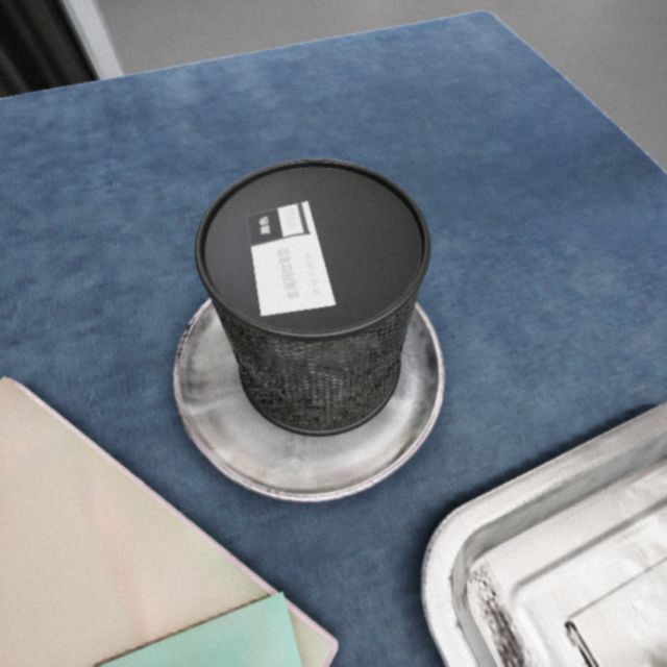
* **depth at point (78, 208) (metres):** 0.291
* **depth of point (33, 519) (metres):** 0.181
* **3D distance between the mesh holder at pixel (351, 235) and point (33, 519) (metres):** 0.181
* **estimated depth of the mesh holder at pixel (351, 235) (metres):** 0.150
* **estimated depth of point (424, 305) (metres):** 0.251
